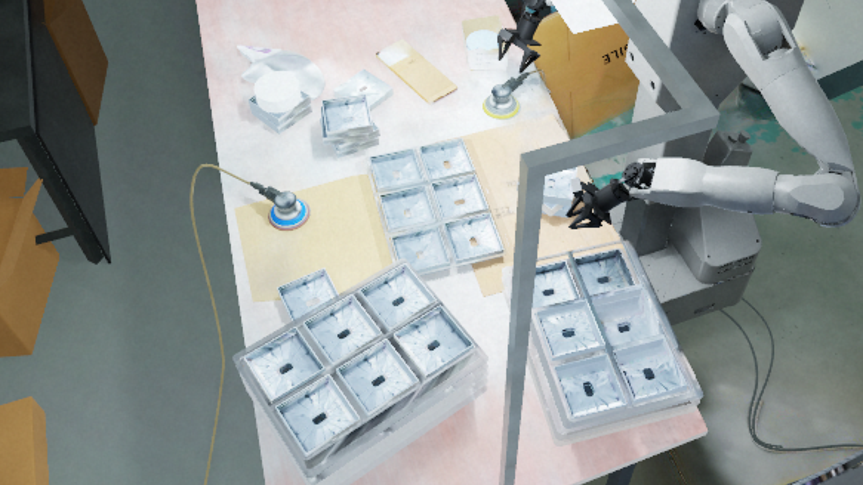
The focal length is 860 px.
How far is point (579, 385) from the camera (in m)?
1.980
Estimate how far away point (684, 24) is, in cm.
206.8
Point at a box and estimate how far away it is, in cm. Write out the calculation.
Location: (581, 320)
Opposite edges: (541, 336), (596, 323)
Size in the image = sqrt((596 - 541)**2 + (336 - 323)**2) = 57 px
Real size ~ 14.3 cm
Depth = focal length * real size / size in the image = 860 * 14.3 / 57 = 215.8 cm
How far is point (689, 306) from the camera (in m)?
2.868
